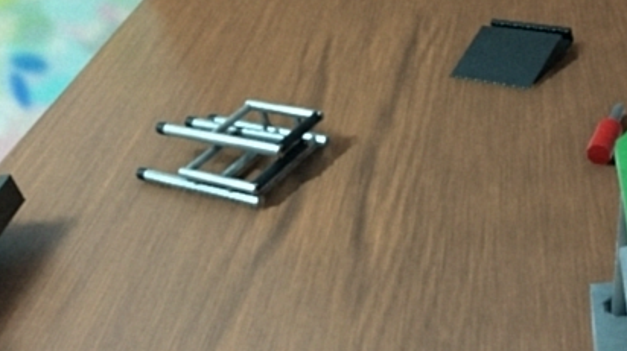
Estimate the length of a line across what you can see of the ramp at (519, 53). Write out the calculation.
True size ≈ 6.5 cm
Edges: (468, 46), (561, 60)
Apparent size = √((561 - 468)² + (60 - 46)²) = 94 px
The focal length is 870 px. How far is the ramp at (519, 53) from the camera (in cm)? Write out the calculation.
Distance = focal length · true size / apparent size = 870 · 6.5 / 94 = 60.2 cm
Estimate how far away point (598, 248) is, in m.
0.426
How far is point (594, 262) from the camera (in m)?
0.418
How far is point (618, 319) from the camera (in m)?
0.279
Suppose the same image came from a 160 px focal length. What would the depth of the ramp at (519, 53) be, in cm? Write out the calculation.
Distance = focal length · true size / apparent size = 160 · 6.5 / 94 = 11.1 cm
